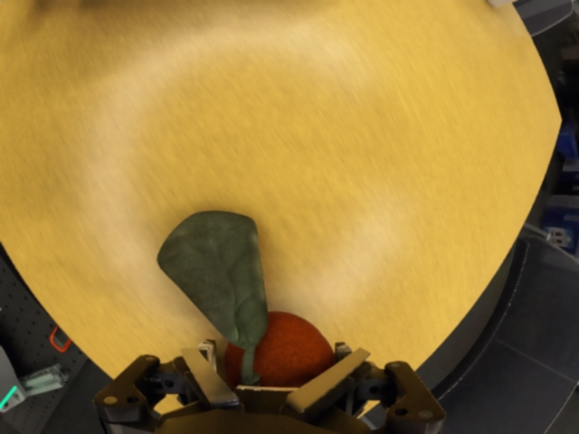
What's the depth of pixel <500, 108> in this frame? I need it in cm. 24.1cm
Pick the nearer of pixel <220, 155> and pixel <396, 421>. Pixel <396, 421>
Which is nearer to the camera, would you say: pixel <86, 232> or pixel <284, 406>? Pixel <284, 406>
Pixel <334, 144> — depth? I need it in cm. 18.5cm
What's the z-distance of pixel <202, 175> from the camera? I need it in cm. 16.4cm
